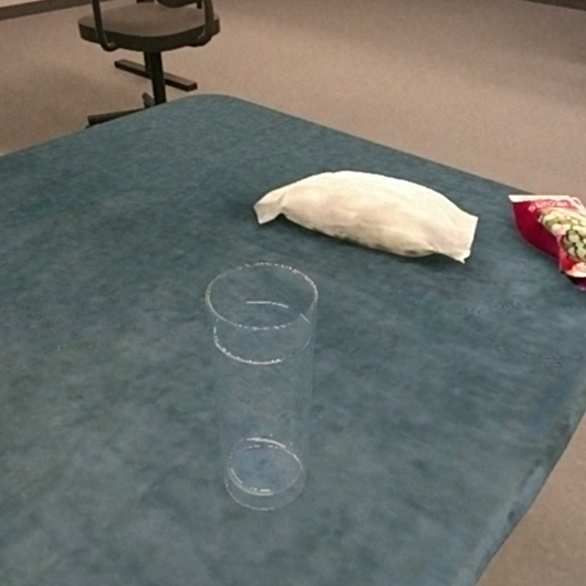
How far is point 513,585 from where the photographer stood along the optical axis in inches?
42.56

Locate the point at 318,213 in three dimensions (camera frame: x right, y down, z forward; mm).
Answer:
(26, -78, 604)

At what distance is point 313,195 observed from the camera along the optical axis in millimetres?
609

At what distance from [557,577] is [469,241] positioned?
33.15 inches

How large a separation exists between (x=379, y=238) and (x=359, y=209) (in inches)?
1.32

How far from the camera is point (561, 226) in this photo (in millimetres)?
552

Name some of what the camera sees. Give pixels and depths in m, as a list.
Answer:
- white pouch (335, 199): 0.596 m

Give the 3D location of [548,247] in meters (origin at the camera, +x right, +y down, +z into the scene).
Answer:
(0.249, -0.044, 0.587)

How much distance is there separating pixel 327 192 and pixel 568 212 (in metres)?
0.231

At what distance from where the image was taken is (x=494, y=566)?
1110 millimetres

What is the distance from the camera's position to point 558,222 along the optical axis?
0.557m

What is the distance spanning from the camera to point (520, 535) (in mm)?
1163

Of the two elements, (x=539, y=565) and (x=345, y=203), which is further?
(x=539, y=565)

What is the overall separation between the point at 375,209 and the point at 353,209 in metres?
0.022

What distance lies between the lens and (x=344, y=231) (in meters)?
0.605

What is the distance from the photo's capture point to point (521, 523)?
1185 mm
